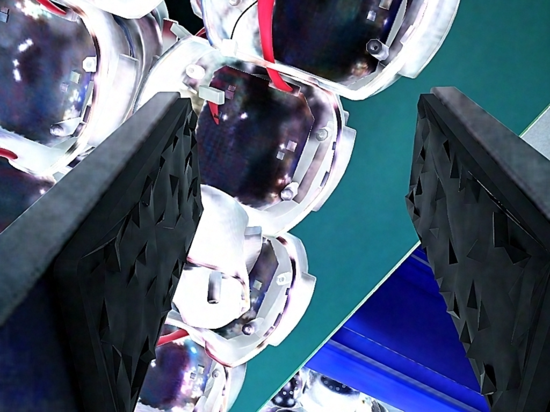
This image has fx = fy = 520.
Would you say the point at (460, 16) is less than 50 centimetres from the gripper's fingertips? yes
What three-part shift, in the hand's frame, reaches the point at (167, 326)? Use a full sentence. For the tool tip to get to the point at (167, 326), move it 7.0 centimetres to the left, 15.5 centimetres down and 13.4 centimetres forward.
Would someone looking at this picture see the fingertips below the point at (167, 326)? No.
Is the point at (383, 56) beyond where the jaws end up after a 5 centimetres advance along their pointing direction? yes
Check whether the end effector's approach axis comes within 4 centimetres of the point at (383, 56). yes
